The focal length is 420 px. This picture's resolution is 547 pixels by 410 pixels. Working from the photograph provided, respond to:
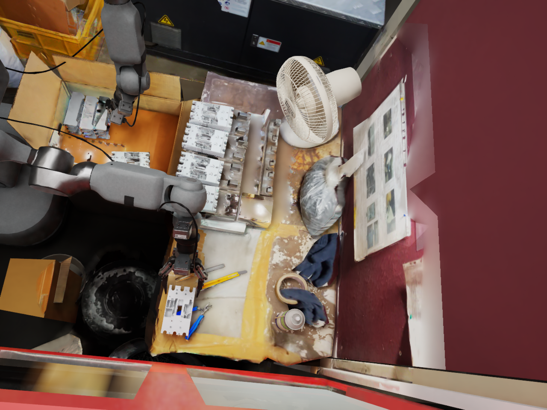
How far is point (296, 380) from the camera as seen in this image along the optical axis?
114.0 centimetres

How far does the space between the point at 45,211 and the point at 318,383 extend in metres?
1.25

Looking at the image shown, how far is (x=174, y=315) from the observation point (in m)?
1.16

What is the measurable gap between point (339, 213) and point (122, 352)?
3.191 feet

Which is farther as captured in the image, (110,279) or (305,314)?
(110,279)

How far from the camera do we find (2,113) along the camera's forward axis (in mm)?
1741

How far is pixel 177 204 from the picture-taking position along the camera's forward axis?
3.519 feet

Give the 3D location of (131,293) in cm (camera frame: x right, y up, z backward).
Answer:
(-61.3, -38.3, -181.2)

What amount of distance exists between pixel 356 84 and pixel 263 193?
17.14 inches

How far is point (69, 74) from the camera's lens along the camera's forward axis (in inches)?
56.52

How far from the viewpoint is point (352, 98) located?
128.6 cm

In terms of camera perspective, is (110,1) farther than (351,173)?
No

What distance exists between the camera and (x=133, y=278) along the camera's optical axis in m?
1.84

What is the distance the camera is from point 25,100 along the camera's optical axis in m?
1.31

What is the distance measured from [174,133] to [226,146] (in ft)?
1.27

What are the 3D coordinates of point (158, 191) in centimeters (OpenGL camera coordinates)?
(-29.5, 3.5, -107.5)

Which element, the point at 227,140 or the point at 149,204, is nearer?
the point at 149,204
